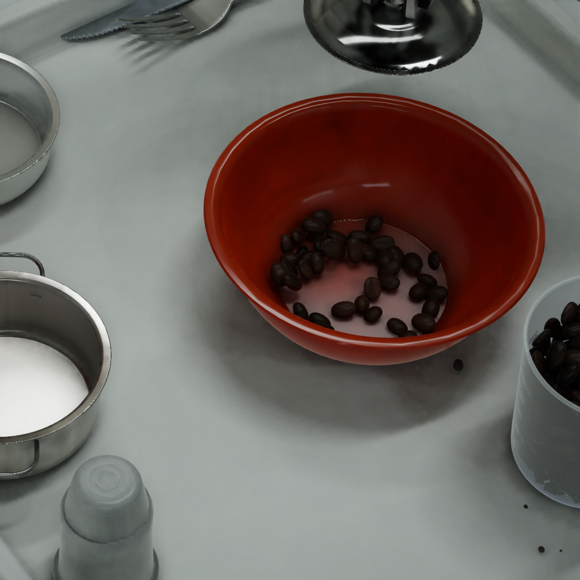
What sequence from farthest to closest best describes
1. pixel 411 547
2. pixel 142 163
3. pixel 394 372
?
pixel 142 163
pixel 394 372
pixel 411 547

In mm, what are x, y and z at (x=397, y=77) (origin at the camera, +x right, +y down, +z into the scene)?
(59, -117, 1063)

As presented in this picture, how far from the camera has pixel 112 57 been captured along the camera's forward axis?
1.055 metres

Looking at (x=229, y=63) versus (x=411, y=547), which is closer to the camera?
(x=411, y=547)

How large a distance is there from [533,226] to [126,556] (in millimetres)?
260

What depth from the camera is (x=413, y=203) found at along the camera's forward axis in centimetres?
98.7

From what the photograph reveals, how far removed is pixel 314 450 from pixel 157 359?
9.0cm

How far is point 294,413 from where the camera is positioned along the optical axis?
0.913m

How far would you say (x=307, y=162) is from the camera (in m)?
0.978

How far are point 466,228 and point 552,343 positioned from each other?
126 millimetres

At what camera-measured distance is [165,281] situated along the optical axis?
3.142 feet

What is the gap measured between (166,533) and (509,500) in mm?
159

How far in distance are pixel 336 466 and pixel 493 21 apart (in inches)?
12.72

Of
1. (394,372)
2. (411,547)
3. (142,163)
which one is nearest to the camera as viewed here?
(411,547)

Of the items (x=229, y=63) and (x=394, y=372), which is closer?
(x=394, y=372)

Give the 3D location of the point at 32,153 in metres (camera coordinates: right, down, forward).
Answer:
(-0.133, -0.070, 1.002)

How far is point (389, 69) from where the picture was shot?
979 mm

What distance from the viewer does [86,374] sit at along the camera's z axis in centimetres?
91.4

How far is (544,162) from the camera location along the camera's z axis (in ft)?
3.382

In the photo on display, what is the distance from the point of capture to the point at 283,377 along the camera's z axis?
92.6cm

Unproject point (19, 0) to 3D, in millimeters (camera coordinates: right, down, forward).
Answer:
(-152, -163, 1086)

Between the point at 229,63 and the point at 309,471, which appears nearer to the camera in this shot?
the point at 309,471

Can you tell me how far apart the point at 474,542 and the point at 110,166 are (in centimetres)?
28.2
